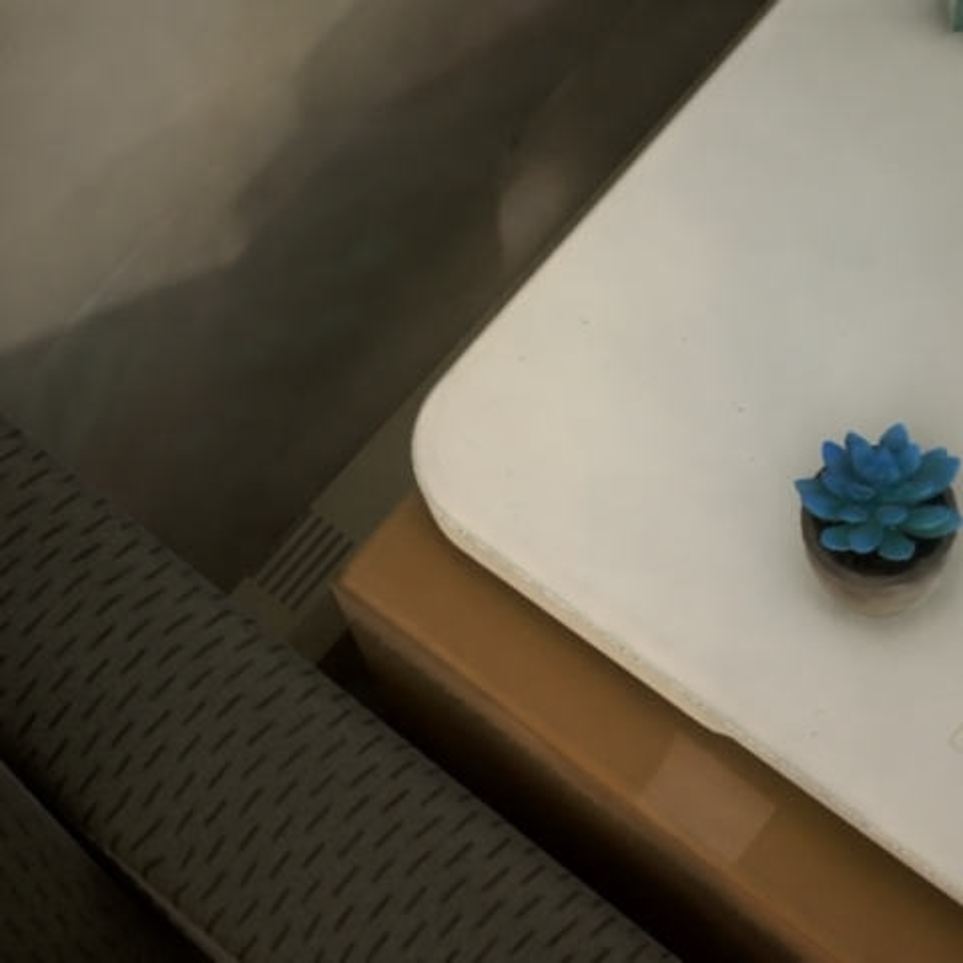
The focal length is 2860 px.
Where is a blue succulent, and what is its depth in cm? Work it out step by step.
Pixel: (889, 494)
Endpoints: (873, 445), (898, 615)
Apparent span = √((898 - 873)² + (615 - 445)²) = 172 px
True span ≈ 7.1 cm
Distance = focal length · true span / apparent span = 2860 · 7.1 / 172 = 118.1 cm
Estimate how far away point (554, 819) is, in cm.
130.2
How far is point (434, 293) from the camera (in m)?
1.660
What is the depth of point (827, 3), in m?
1.262
